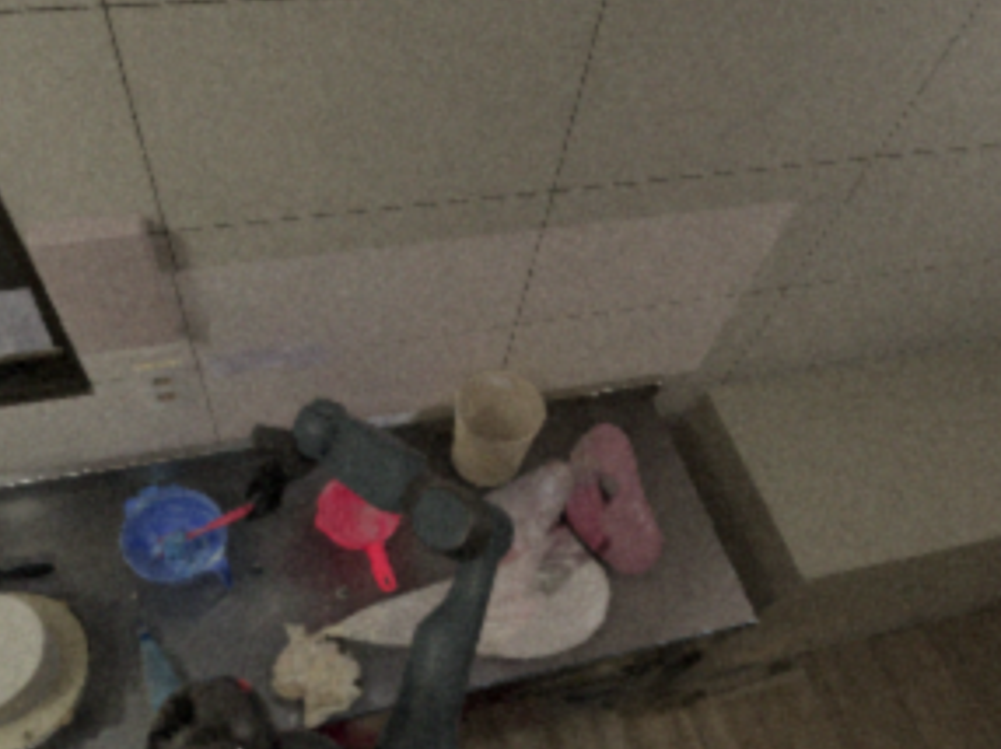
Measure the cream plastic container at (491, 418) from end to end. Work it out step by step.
True size ≈ 24.4 cm
Edge pixels: (495, 485), (502, 371)
Size in the image = √((502 − 495)² + (485 − 371)²) = 114 px
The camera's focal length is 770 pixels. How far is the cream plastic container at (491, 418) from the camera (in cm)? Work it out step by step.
Distance from the camera = focal length × true size / size in the image = 770 × 24.4 / 114 = 164.8 cm
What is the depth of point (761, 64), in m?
1.129
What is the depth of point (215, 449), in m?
1.602
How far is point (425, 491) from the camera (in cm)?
103.2
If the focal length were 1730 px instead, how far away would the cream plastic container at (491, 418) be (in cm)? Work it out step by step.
Distance from the camera = focal length × true size / size in the image = 1730 × 24.4 / 114 = 370.3 cm
